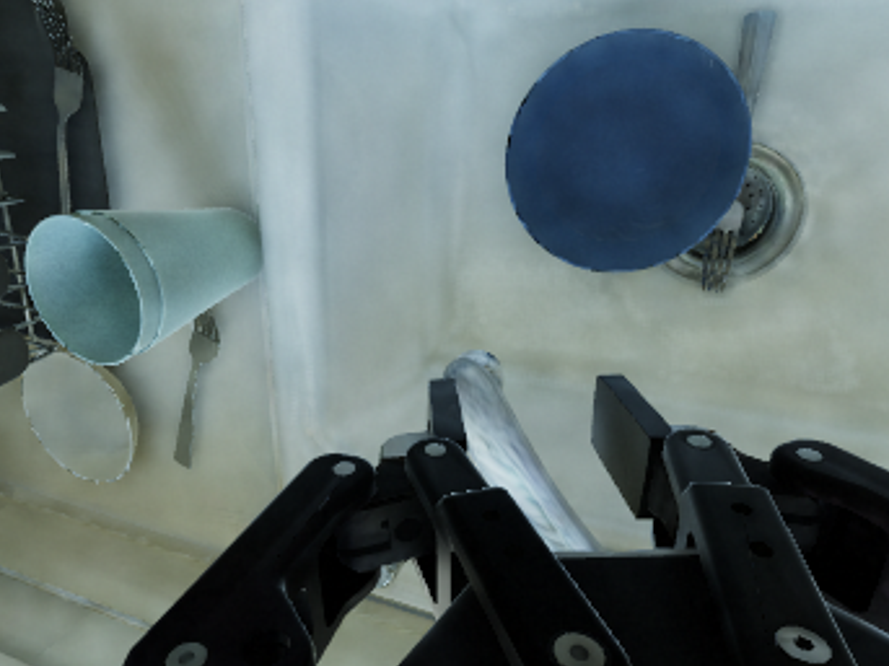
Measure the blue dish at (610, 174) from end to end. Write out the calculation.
True size ≈ 17.2 cm
Edges: (505, 150), (751, 150)
Size in pixels = 751 - 505 = 246 px
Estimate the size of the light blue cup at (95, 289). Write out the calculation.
True size ≈ 8.9 cm
Edges: (47, 218), (137, 352)
Size in pixels = √((137 - 47)² + (352 - 218)²) = 161 px
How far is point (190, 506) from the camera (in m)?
0.613
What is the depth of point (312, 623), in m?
0.103
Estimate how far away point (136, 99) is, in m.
0.456
